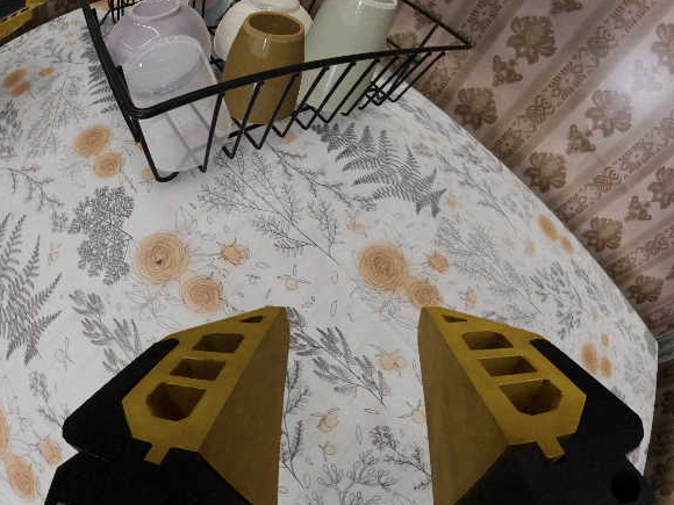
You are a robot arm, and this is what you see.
Is the black wire dish rack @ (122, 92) inside 310 millimeters of the manipulator's finger tips? (Y/N) -> Y
How far must I push the gripper forward so the fingertips line up with point (159, 262)? In mm, please. -> 94 millimeters
Is point (302, 118) found on the right side of the jaws from the camera's view? (Y/N) -> N
How far apart sideways are the gripper tips and point (364, 230), and in what direction? In mm, please. -> right by 4 millimeters
remaining fingertip advance to point (302, 118)? In mm, please. -> 268 millimeters
How much approach distance remains between the fingertips and point (364, 230)? In mm, please. -> 171 millimeters
